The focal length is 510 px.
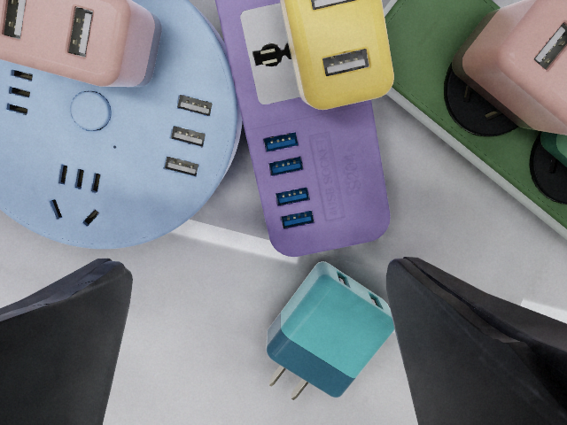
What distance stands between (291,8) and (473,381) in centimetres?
10.4

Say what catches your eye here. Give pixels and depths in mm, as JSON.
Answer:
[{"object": "pink plug", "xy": [548, 50], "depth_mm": 144}]

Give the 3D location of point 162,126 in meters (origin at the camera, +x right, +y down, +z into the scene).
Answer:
(-0.046, -0.033, 0.193)

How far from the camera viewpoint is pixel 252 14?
0.183m

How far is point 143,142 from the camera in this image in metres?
0.195

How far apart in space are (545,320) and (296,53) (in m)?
0.094

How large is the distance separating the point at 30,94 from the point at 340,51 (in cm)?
12.0

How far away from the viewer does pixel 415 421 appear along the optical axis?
10.21 inches

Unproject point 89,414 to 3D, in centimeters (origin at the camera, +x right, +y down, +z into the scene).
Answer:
(-4.4, 4.6, 11.7)

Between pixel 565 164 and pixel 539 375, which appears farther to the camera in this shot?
pixel 565 164

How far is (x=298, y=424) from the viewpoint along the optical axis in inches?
10.21

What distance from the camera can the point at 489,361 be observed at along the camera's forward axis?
0.295ft

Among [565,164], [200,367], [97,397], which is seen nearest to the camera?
[97,397]

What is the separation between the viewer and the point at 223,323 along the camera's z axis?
24.6 centimetres

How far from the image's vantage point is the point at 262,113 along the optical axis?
0.191m

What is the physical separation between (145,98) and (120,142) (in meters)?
0.019

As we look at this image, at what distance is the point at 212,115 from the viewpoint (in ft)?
0.631

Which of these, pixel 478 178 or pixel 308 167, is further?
pixel 478 178
